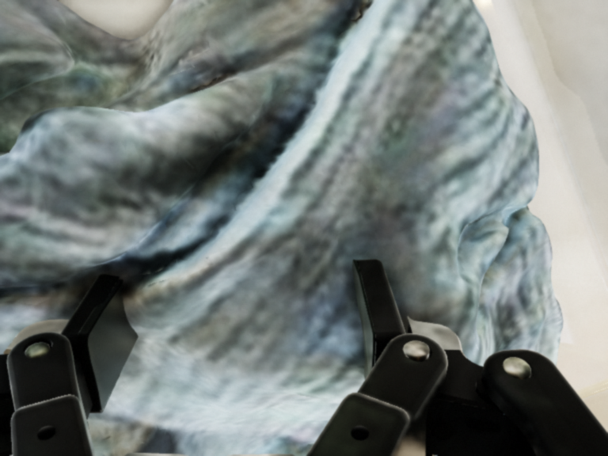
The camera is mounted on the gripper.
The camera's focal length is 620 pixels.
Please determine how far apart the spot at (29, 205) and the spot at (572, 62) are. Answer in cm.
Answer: around 15 cm
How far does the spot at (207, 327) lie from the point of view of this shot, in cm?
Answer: around 16 cm
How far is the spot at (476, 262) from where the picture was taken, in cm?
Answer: around 17 cm
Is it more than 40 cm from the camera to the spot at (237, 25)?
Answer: no
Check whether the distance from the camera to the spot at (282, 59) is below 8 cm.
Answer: no
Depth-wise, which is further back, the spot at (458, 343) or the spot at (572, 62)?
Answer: the spot at (572, 62)
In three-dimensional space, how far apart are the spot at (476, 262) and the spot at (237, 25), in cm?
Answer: around 9 cm
